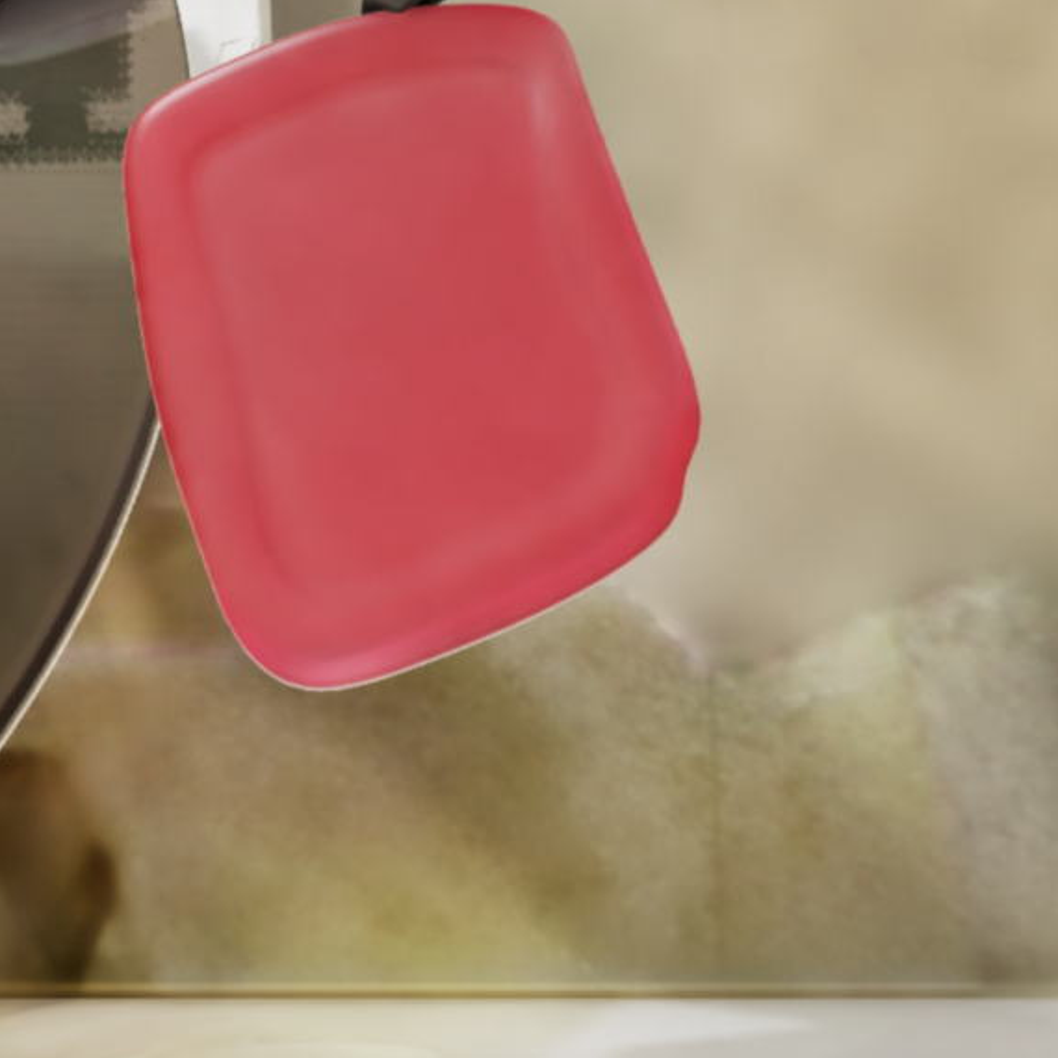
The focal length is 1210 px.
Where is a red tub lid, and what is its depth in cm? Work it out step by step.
Position in the image: (490, 362)
Endpoints: (160, 423), (643, 242)
Span in pixels = √((643 - 160)² + (423 - 242)²) = 516 px
True span ≈ 17.2 cm
Depth = focal length · true span / span in pixels = 1210 · 17.2 / 516 = 40.3 cm
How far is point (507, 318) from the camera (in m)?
0.40
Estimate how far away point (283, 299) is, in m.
0.41
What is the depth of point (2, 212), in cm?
62.3
